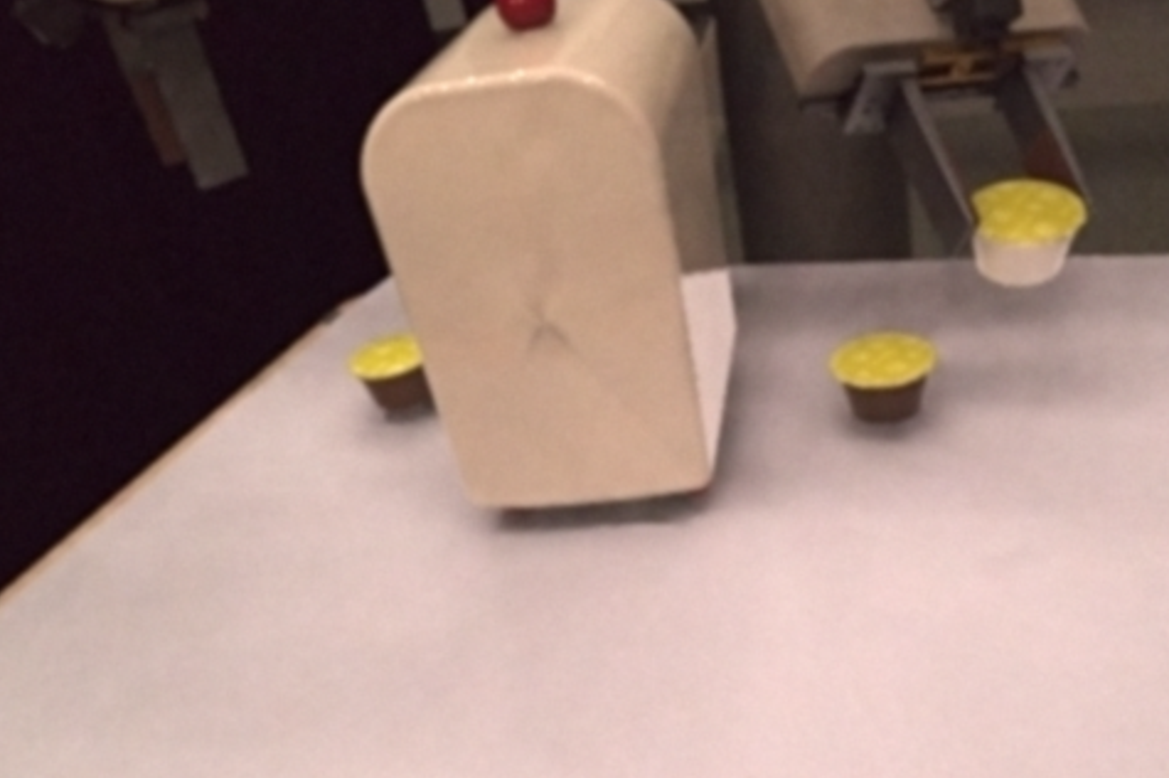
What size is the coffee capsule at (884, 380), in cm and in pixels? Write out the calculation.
True span ≈ 4.3 cm
Edge pixels: (839, 380), (927, 380)
Span in pixels = 927 − 839 = 88 px
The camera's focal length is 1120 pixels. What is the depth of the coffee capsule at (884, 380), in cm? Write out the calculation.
Distance = focal length × true span / span in pixels = 1120 × 4.3 / 88 = 54.7 cm
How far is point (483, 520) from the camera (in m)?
0.563
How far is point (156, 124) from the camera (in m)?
0.643
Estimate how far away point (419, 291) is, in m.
0.472
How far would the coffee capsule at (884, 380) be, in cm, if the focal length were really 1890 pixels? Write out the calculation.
Distance = focal length × true span / span in pixels = 1890 × 4.3 / 88 = 92.4 cm
